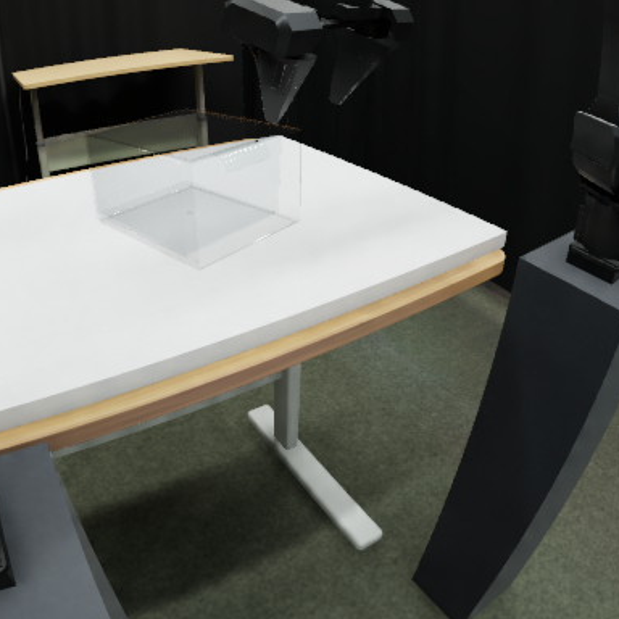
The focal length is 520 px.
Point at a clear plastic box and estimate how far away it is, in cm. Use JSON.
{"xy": [176, 186], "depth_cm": 47.6}
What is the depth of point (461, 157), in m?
1.676
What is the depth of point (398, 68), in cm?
187.1
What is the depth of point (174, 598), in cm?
80.5
